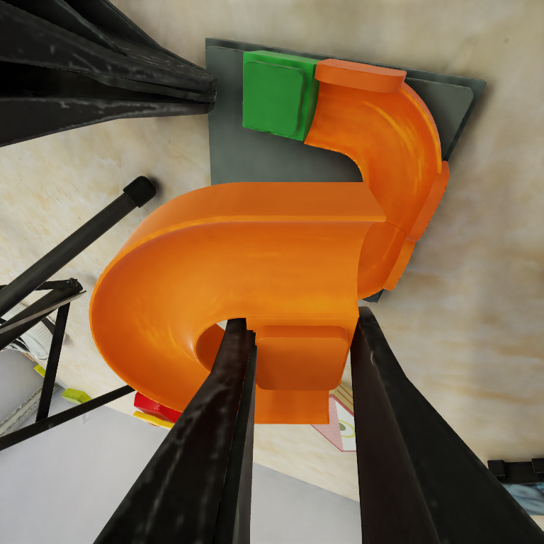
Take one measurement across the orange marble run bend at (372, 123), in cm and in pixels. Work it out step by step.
Physical size ≈ 7.0 cm
Opposite edges: (316, 70), (444, 192)
Size in the image = √((444 - 316)² + (192 - 70)²) = 177 px
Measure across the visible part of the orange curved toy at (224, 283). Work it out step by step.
Physical size ≈ 6.4 cm
Opposite edges: (116, 253), (357, 320)
Size in the image = √((357 - 116)² + (320 - 253)²) = 250 px
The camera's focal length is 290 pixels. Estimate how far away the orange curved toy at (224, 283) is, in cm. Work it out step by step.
Distance from the camera = focal length × physical size / size in the image = 290 × 6.4 / 250 = 7.4 cm
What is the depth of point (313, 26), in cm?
13.2
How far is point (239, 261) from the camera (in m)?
0.08
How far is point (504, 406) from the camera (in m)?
0.22
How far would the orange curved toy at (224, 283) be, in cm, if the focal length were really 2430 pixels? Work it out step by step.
Distance from the camera = focal length × physical size / size in the image = 2430 × 6.4 / 250 = 62.2 cm
